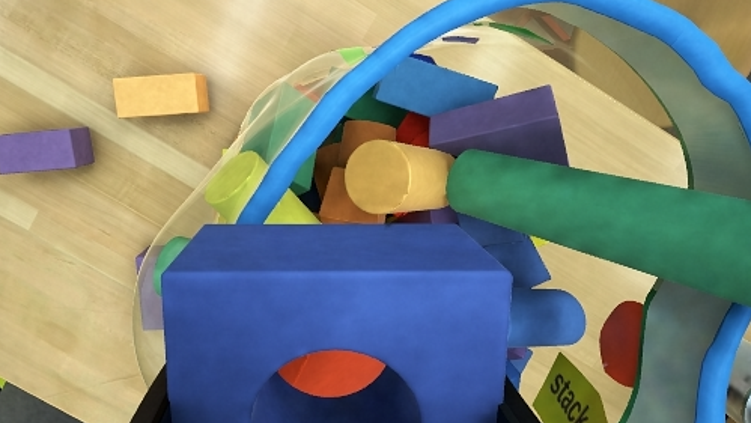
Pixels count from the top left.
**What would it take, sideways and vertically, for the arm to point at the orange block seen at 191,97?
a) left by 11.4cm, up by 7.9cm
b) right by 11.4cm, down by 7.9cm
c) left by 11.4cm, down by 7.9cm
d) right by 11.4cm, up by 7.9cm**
a)

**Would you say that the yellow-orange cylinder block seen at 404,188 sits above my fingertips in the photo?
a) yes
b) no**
a)

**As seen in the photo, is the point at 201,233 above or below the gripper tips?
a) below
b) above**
b)

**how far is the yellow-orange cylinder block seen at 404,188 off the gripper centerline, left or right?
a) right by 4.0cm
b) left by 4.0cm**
a)

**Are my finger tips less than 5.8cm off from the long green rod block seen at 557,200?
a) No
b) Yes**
a)

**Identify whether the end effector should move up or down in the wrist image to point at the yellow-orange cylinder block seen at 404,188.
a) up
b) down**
a)

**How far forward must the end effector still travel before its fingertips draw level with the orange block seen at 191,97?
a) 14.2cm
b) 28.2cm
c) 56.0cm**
b)

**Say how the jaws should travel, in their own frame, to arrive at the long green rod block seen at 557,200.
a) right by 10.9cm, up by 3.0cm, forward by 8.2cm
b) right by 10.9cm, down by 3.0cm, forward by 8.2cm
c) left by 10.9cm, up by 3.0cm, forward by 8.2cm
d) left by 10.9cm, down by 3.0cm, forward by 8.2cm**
a)

